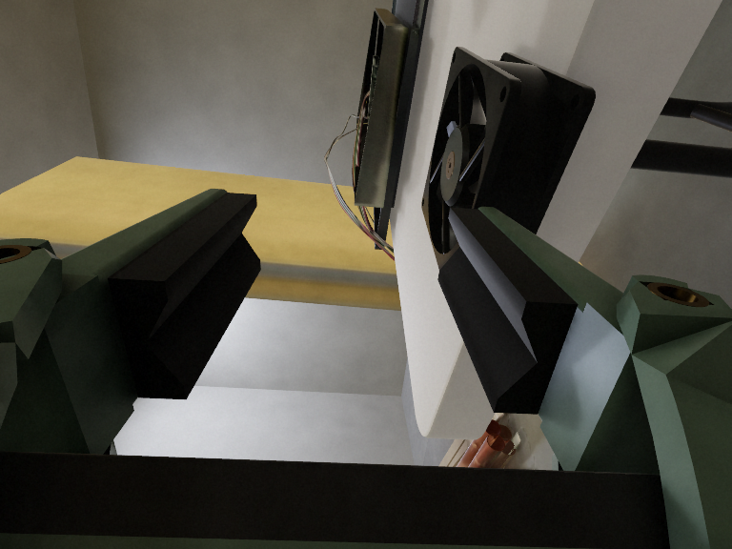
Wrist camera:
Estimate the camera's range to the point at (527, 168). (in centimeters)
11.8
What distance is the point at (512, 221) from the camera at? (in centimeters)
8.5
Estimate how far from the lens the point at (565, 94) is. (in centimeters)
11.2
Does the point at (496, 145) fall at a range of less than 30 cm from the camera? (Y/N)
Y
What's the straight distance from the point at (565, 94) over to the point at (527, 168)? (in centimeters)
2.3
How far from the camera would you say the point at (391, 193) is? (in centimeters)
46.4
